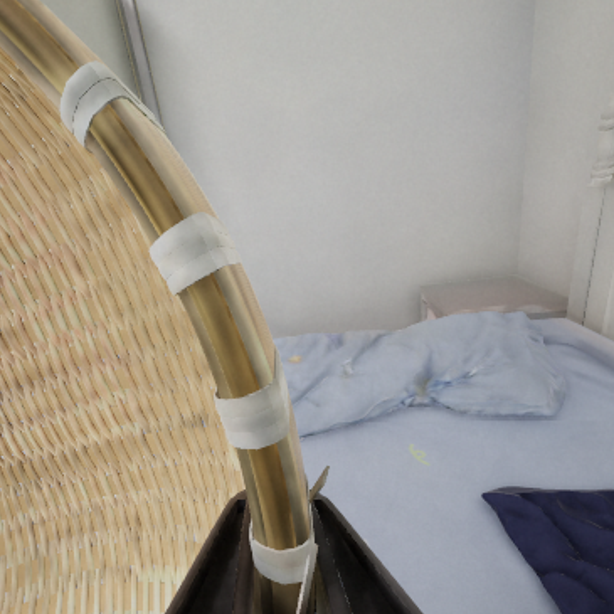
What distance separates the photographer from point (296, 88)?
1.387 metres

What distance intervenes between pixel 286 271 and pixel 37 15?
5.294 feet

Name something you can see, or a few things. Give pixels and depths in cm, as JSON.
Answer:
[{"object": "light blue quilt", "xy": [369, 384], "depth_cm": 83.2}]

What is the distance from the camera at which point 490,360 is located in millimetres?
857

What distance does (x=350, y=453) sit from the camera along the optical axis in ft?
2.094

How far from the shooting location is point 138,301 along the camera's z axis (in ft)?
0.383

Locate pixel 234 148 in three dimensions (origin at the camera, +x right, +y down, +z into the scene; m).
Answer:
(-0.358, -0.743, 1.468)

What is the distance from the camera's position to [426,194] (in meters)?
1.510

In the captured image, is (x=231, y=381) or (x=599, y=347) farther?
(x=599, y=347)

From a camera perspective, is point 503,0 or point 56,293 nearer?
point 56,293

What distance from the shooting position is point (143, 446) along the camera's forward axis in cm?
13.4

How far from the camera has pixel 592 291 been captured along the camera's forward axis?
3.405 ft

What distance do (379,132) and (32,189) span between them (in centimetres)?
155.4

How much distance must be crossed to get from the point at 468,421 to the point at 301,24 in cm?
155.3

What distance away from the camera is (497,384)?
30.06 inches

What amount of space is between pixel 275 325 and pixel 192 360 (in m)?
1.636

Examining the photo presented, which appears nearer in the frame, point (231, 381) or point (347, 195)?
point (231, 381)

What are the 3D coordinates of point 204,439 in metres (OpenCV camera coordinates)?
(-0.043, 0.055, 0.125)
